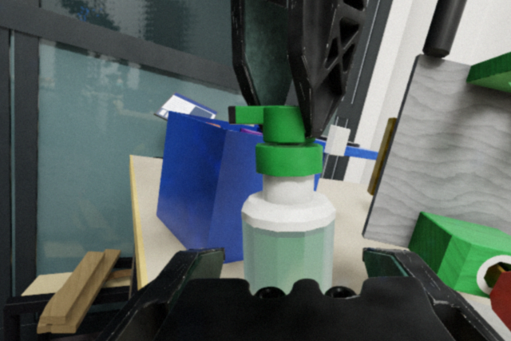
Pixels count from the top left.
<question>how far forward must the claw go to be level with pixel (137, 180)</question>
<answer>approx. 0.321 m</answer>
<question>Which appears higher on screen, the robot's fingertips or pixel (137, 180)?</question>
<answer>pixel (137, 180)</answer>
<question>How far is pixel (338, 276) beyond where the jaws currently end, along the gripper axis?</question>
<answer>approx. 0.146 m</answer>
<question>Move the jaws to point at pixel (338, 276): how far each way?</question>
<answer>0.048 m to the right, then 0.100 m down</answer>
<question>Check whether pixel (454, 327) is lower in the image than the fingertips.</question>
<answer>yes</answer>
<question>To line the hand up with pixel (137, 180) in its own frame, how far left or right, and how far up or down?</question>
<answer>0.228 m to the left, then 0.042 m down</answer>
